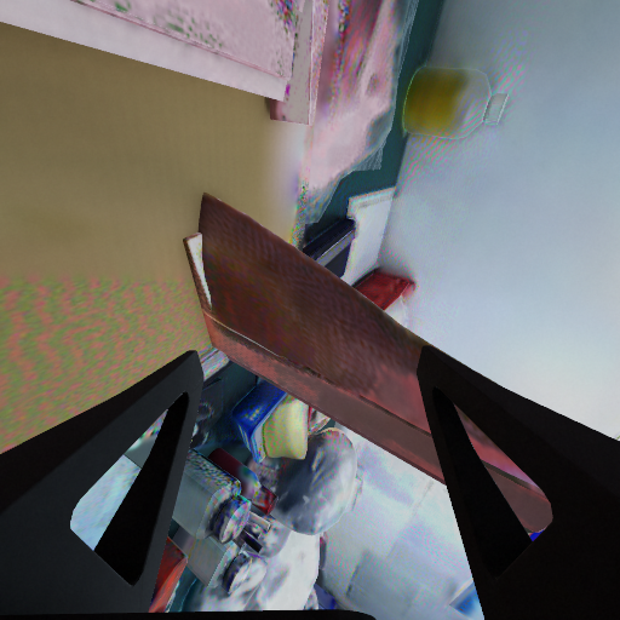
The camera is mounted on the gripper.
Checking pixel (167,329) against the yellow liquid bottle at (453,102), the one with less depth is pixel (167,329).
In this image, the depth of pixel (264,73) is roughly 7 inches.
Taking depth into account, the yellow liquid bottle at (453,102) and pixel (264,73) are 26 inches apart.
